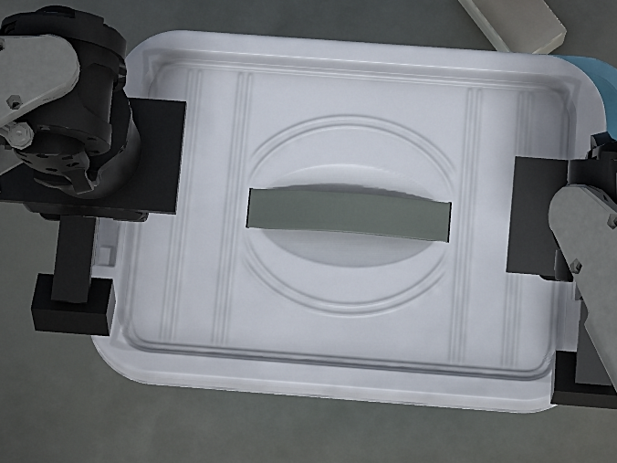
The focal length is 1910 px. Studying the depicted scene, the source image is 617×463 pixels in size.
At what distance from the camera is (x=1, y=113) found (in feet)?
3.00

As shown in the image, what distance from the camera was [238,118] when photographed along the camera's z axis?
3.916 feet

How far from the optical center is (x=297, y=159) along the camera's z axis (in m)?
1.19

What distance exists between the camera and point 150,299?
1167mm

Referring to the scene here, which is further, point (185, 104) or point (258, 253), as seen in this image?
point (258, 253)

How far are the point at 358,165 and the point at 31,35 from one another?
0.30m

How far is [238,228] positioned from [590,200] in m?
0.33

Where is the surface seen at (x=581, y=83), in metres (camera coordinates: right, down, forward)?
(0.169, -0.091, 1.180)

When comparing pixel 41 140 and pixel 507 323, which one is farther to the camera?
pixel 507 323

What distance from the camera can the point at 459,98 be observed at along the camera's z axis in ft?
3.91

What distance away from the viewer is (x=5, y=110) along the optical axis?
916mm

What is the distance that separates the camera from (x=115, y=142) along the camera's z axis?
1.02 m

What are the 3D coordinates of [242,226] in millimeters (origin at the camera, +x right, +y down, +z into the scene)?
(-41, -3, 1176)

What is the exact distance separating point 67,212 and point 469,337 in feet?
0.83

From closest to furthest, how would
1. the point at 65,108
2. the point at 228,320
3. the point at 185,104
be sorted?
the point at 65,108, the point at 185,104, the point at 228,320

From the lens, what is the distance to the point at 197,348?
3.793 feet

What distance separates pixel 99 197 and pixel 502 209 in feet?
0.84

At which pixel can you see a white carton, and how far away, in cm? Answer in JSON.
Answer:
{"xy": [505, 12], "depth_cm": 137.8}
